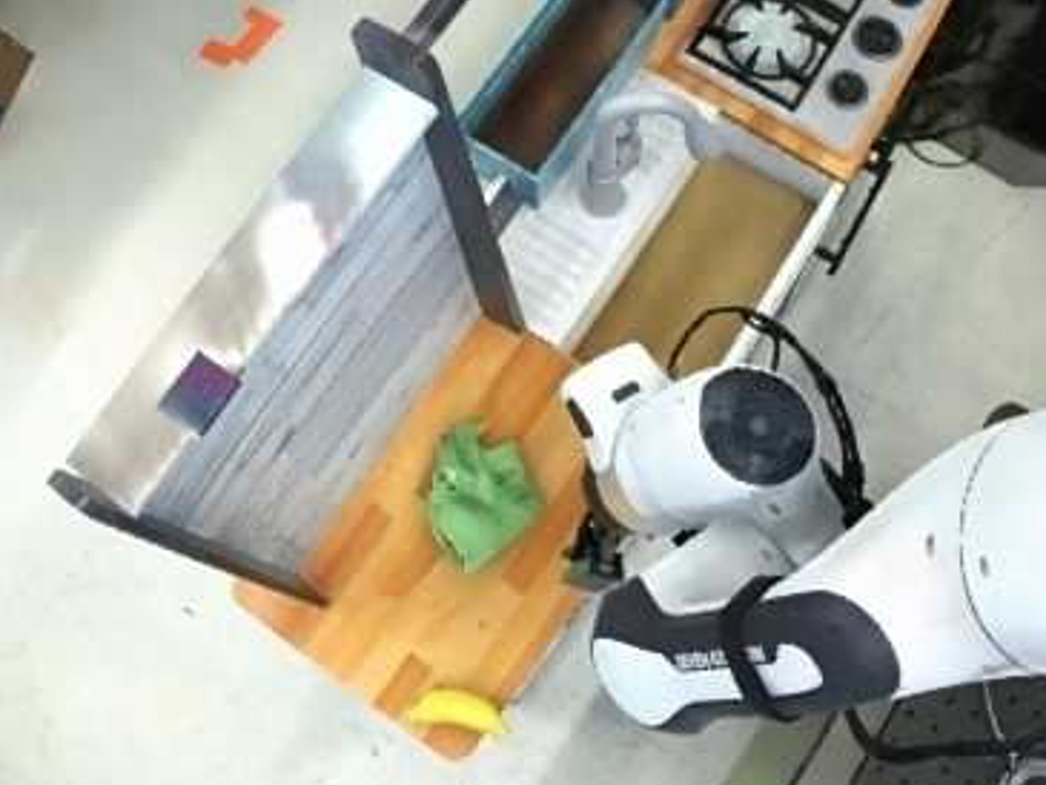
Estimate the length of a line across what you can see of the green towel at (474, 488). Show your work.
Actual span ≈ 12.1 cm
Endpoints: (448, 432), (502, 546)
Apparent span = √((502 − 448)² + (546 − 432)²) = 126 px
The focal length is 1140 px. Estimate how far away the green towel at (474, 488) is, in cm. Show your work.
Distance from the camera = focal length × actual span / apparent span = 1140 × 12.1 / 126 = 109.5 cm
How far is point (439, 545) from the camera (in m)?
1.103
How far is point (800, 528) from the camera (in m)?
0.603
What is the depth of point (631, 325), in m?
1.239
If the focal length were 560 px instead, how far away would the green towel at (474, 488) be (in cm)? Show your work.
Distance from the camera = focal length × actual span / apparent span = 560 × 12.1 / 126 = 53.8 cm
